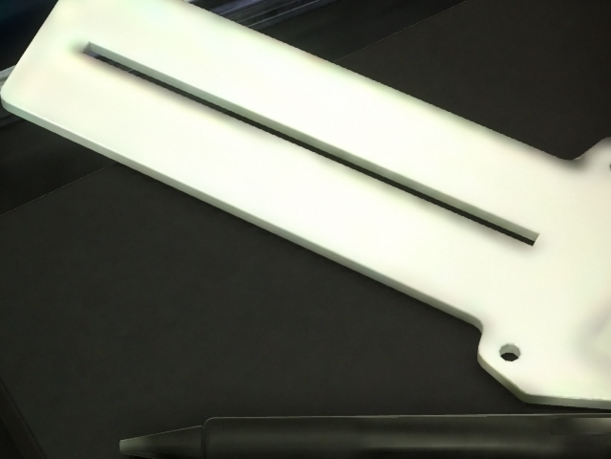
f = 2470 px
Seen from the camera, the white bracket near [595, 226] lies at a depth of 20 in.
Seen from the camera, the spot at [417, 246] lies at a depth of 20 in.
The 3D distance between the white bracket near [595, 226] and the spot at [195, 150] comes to 3 in.
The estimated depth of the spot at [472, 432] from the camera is 18 in.
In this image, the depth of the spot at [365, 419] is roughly 18 in.
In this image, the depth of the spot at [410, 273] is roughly 19 in.
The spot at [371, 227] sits 20 in from the camera.
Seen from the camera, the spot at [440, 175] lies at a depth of 20 in.
